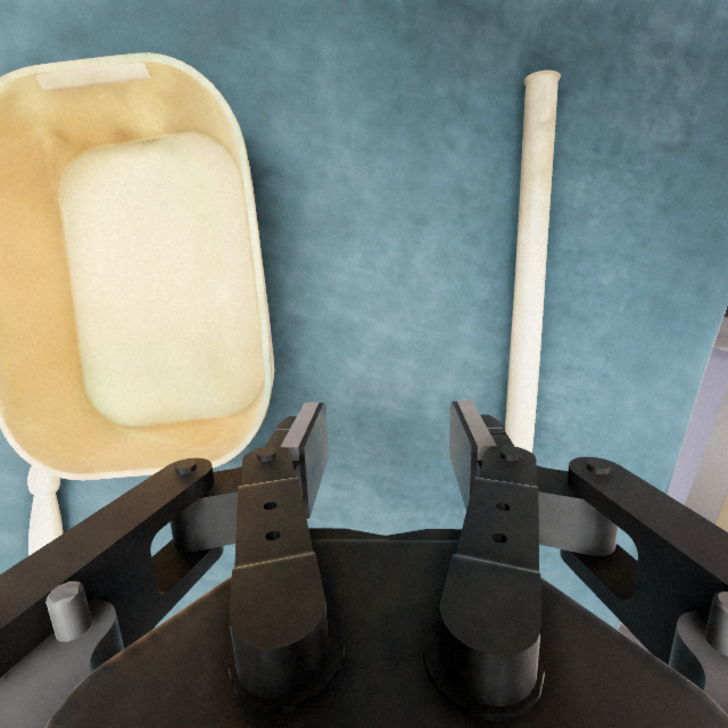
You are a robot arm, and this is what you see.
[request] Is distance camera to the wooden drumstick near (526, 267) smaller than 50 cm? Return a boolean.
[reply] true
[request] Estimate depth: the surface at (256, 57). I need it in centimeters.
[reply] approximately 22.5 cm
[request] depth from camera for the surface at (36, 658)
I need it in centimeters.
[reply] approximately 6.8 cm
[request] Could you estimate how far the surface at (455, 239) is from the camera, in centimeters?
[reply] approximately 23.9 cm
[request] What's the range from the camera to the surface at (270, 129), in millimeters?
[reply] approximately 230 mm
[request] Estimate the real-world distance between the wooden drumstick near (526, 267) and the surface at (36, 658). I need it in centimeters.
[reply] approximately 22.8 cm
